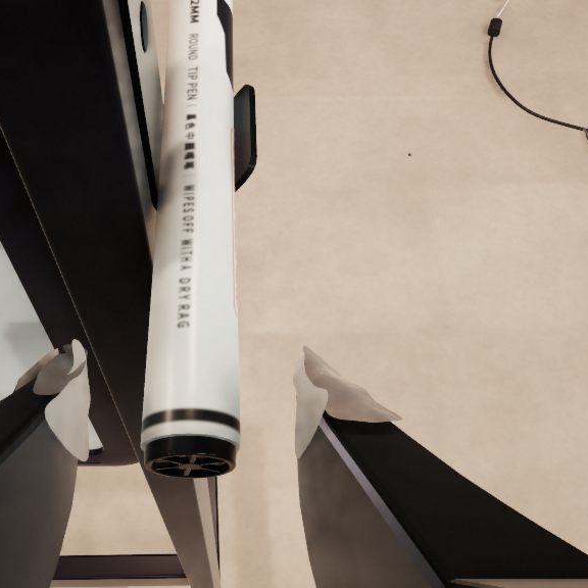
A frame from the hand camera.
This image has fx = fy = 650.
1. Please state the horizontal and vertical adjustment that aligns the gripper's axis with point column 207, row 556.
The alignment correction needed for point column 207, row 556 in the gripper's own frame is 0.6cm to the left and 26.7cm down.
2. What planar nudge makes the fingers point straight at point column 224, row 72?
Move the gripper 0.5cm to the right and 4.6cm up.
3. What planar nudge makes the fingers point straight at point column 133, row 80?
Move the gripper 0.9cm to the left and 4.9cm up.
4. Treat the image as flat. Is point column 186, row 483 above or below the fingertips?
In the image, point column 186, row 483 is below the fingertips.
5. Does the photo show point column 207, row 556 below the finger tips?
Yes.
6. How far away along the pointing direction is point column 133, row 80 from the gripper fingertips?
1.6cm in the pointing direction.
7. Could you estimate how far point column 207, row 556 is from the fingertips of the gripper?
I estimate 34.1cm.
